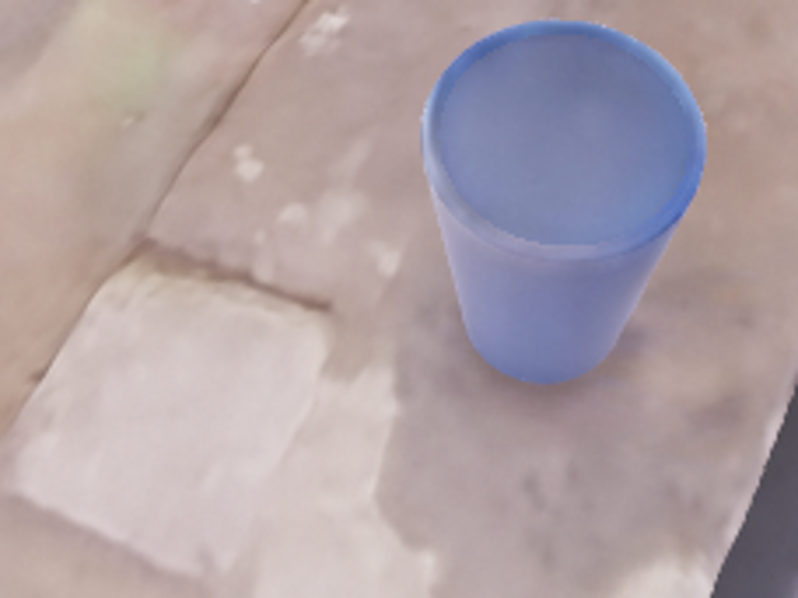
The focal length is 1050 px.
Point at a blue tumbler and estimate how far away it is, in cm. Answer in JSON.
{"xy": [614, 159], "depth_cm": 27.6}
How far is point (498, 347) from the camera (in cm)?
34.4
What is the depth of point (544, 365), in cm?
34.7
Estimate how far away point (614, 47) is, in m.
0.289
